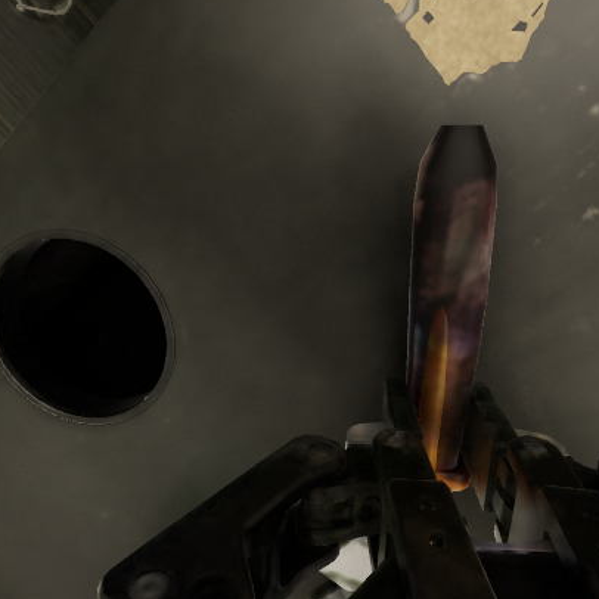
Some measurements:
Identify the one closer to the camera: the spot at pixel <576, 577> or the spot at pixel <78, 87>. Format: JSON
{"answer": "spot at pixel <576, 577>"}

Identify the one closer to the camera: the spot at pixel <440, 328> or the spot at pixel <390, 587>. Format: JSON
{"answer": "spot at pixel <390, 587>"}

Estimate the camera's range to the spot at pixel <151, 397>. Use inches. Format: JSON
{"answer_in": 8.2}

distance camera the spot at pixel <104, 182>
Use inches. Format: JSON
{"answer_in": 7.3}

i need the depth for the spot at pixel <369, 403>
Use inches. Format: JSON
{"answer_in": 7.5}

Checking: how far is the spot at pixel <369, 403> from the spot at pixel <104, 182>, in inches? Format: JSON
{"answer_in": 4.8}

